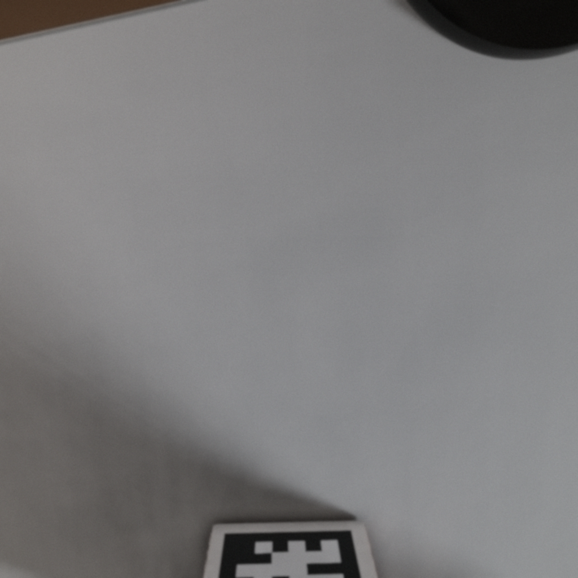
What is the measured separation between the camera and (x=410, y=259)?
136 millimetres

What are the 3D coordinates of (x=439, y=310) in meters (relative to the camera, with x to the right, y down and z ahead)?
(0.037, 0.005, 0.139)

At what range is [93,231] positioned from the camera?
0.437 feet

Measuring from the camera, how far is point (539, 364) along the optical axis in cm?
14.3

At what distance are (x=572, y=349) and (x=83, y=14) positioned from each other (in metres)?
0.479

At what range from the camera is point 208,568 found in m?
0.132

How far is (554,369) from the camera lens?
143 millimetres

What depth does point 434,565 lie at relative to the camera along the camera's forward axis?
0.504ft

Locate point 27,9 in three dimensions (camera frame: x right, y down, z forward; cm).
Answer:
(-20.2, -21.6, 43.7)

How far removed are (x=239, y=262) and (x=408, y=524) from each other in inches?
3.29

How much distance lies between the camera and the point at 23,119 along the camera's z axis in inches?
5.04

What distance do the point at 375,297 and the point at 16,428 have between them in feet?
0.315

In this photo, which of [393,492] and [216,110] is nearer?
[216,110]

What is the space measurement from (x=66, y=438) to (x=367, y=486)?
79 mm

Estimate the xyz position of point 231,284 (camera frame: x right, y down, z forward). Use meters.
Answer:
(-0.014, -0.001, 0.137)

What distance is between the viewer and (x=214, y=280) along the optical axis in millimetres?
136

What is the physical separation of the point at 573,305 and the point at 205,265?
0.091 metres

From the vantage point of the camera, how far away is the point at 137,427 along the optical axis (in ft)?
0.471
